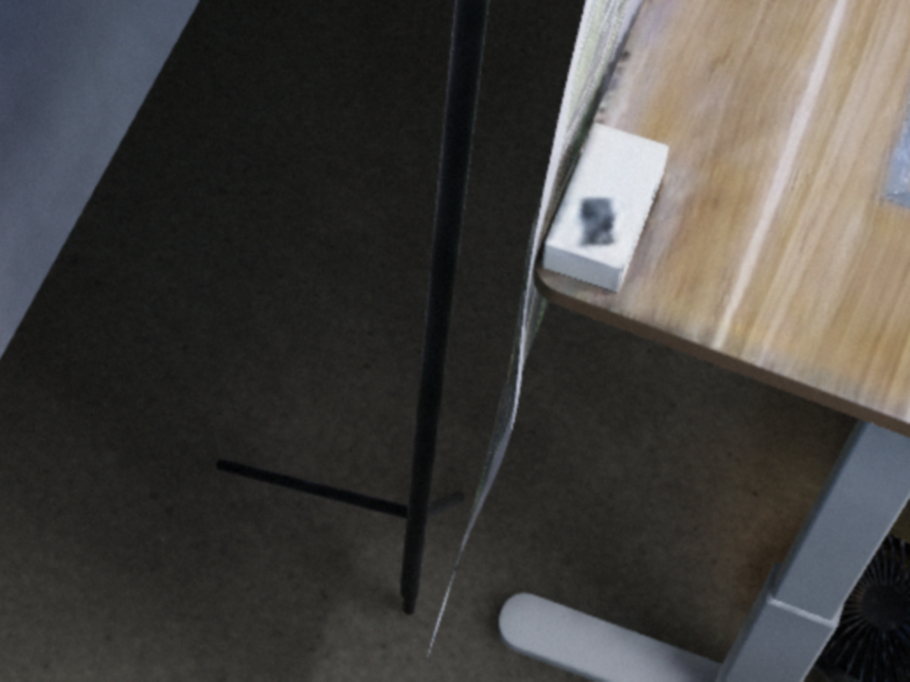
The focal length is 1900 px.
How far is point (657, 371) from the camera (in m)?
2.615
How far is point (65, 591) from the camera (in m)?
2.447
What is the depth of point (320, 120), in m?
2.862
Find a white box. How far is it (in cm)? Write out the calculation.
Location: (622, 190)
Edge pixels: (577, 279), (631, 133)
Size in the image = √((631 - 577)² + (279 - 133)²) = 156 px
Physical size ≈ 14.6 cm
Distance = focal length · physical size / size in the image = 1900 · 14.6 / 156 = 177.8 cm
